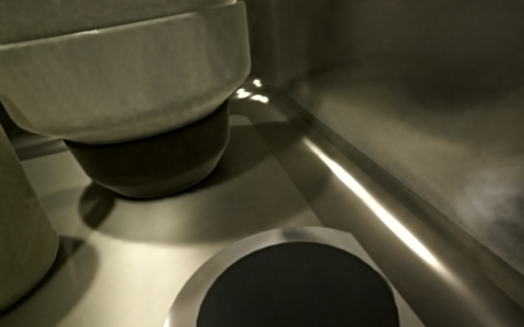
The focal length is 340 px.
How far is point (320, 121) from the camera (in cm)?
27.2
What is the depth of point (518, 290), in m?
0.116
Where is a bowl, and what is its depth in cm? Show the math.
Location: (131, 102)
Opposite edges: (3, 104), (250, 58)
Apparent span = √((250 - 3)² + (104 - 58)²) = 251 px
Actual span ≈ 13.8 cm
Distance from the camera = focal length · actual span / apparent span = 340 · 13.8 / 251 = 18.7 cm
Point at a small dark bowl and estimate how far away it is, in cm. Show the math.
Location: (159, 165)
Opposite edges: (86, 173), (229, 138)
Apparent span = √((229 - 86)² + (173 - 138)²) = 147 px
Actual span ≈ 9.8 cm
Distance from the camera = focal length · actual span / apparent span = 340 · 9.8 / 147 = 22.7 cm
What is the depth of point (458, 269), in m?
0.135
